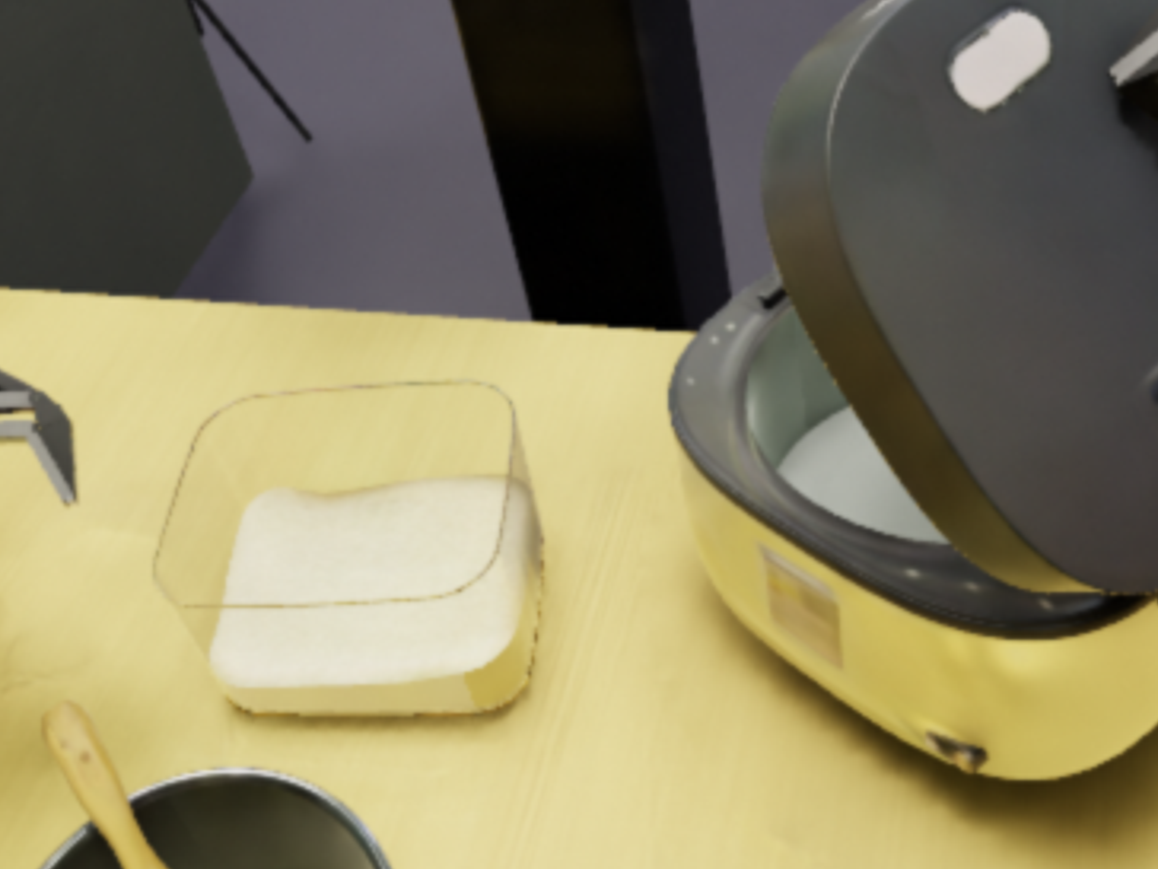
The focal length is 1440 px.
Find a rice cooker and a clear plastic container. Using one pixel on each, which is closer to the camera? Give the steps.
Rice cooker: pixel (955, 256), depth ~ 55.3 cm
Clear plastic container: pixel (386, 650), depth ~ 78.5 cm
Compare the depths: 55.3 < 78.5
Closer: rice cooker
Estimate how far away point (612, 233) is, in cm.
125.3
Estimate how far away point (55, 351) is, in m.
1.20
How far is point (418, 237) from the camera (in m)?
2.43
